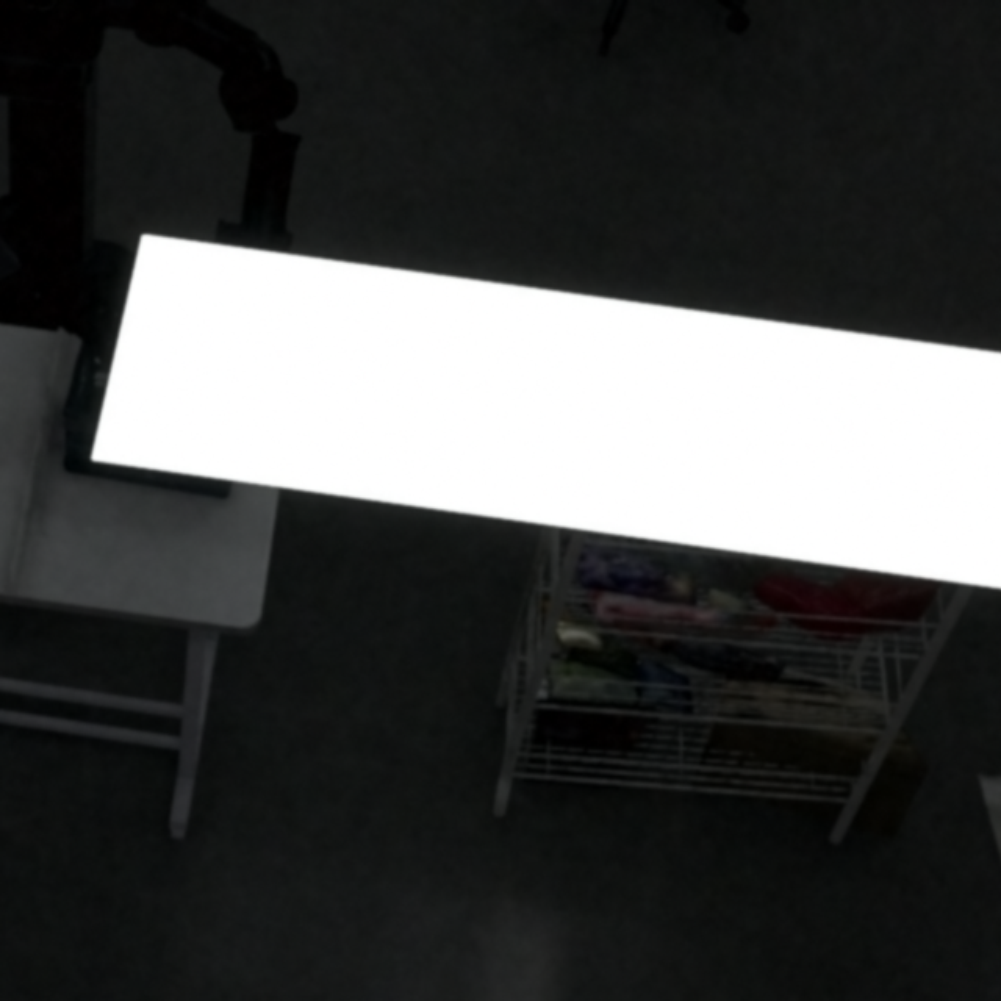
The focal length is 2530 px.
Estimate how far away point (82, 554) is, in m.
4.36
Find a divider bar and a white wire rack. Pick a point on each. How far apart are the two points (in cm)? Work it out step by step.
Divider bar: at (24, 521), depth ≈ 437.2 cm
White wire rack: at (557, 607), depth ≈ 436.2 cm
Offset in the image plane ≈ 93.2 cm
Depth offset = 437.2 - 436.2 = 1.0 cm
Distance = √(offset in the image plane² + depth offset²) = √(93.2² + 1.0²) = 93.2 cm
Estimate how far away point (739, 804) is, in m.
5.02
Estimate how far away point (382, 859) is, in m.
4.89
